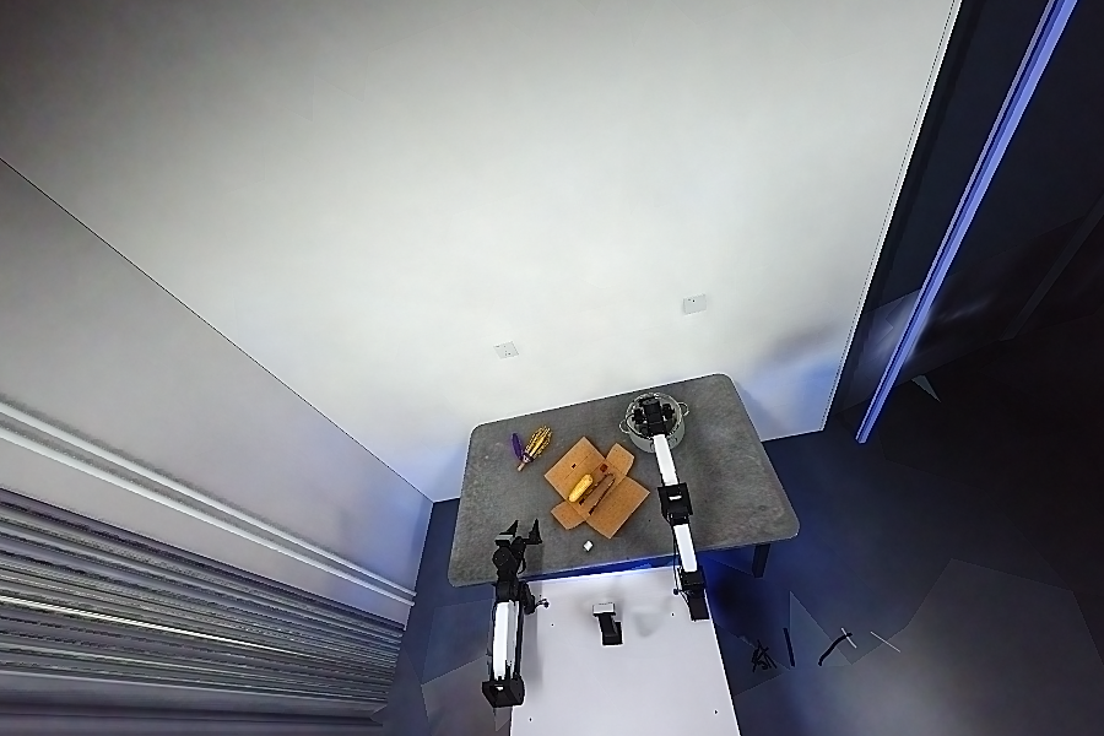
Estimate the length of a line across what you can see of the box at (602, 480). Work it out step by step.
Real span ≈ 40.8 cm
Edge pixels: (560, 523), (630, 453)
Span in the image = √((630 - 560)² + (523 - 453)²) = 99 px
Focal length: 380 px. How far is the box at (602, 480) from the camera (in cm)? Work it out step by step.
Distance from the camera = focal length · real span / span in the image = 380 · 40.8 / 99 = 156.6 cm
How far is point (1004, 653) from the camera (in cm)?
148.2
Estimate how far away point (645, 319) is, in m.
1.609
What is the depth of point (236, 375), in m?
1.565
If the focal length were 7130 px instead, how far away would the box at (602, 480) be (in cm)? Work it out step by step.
Distance from the camera = focal length · real span / span in the image = 7130 · 40.8 / 99 = 2938.4 cm
